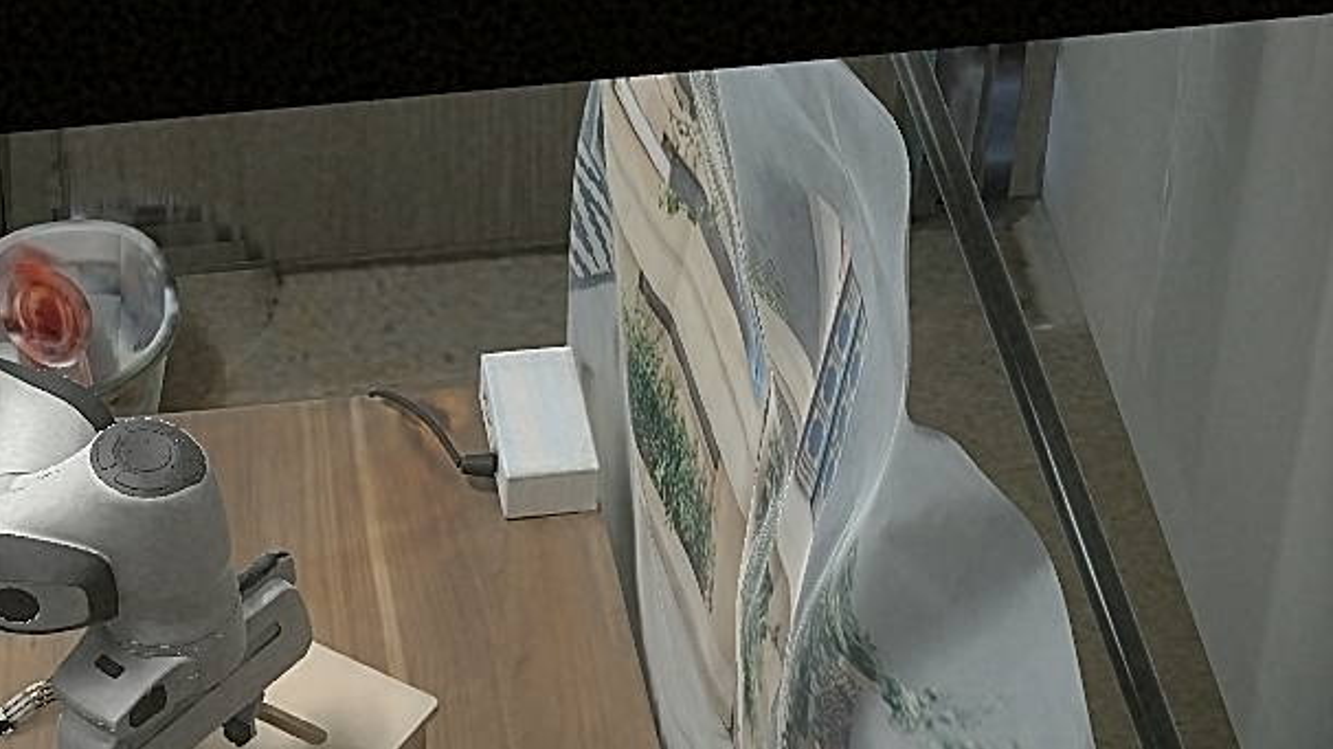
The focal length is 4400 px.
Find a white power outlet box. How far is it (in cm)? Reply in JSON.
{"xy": [541, 418], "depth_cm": 328.7}
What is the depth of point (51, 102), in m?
1.131
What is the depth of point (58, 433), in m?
2.783
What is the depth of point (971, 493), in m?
2.017
